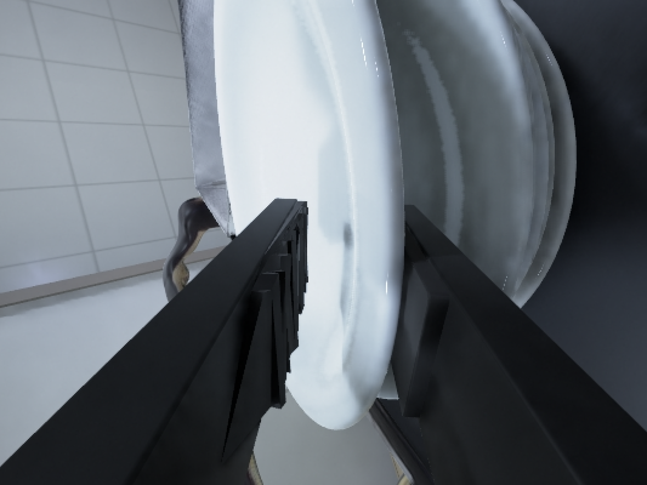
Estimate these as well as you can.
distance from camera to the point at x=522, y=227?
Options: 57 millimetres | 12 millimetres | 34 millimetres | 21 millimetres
57 millimetres

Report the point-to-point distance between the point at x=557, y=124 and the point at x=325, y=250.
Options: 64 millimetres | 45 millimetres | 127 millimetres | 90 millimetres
90 millimetres

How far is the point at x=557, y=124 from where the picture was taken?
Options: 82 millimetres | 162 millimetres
82 millimetres

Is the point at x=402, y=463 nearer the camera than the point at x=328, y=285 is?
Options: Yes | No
No

